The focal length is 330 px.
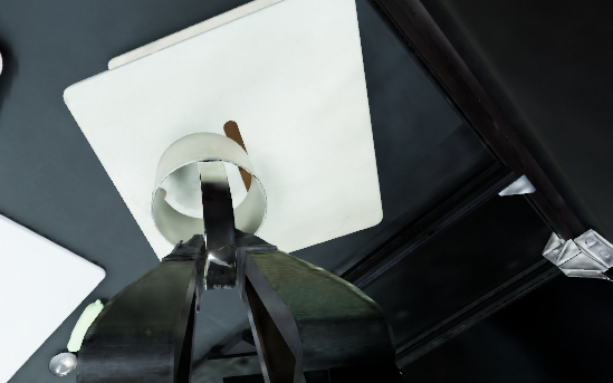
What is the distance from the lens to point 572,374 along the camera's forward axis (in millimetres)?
441

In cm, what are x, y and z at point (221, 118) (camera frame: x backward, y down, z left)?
(-17.4, -4.0, 5.0)

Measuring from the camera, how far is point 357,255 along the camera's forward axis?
1.366 feet

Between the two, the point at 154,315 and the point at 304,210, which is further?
the point at 304,210

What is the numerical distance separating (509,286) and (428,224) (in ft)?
0.588

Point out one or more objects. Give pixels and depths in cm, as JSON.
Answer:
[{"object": "steel biscuit cutter", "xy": [173, 226], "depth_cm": 16.7}]

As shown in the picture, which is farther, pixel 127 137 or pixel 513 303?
pixel 513 303

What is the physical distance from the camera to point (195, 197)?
193 mm

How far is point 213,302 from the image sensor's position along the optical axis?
388 millimetres

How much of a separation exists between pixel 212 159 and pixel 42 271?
29.6 cm

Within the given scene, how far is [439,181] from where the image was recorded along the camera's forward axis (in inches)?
15.50

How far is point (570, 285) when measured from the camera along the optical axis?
1.589 ft

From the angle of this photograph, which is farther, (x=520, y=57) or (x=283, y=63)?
(x=520, y=57)

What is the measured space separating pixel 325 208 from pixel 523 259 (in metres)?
0.366

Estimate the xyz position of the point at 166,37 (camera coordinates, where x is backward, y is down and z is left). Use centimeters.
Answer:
(-22.7, -11.6, 10.8)

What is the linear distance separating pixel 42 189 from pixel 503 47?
37.6 centimetres

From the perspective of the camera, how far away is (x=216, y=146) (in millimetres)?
153

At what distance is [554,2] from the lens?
0.197 m
